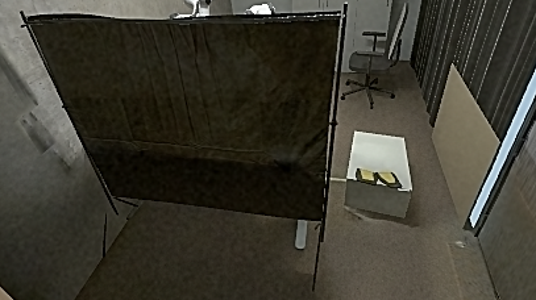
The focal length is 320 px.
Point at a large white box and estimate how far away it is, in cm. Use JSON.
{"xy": [383, 186], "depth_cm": 233.8}
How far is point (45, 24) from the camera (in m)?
1.546
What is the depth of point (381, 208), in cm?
247.2
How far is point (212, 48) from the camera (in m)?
1.476
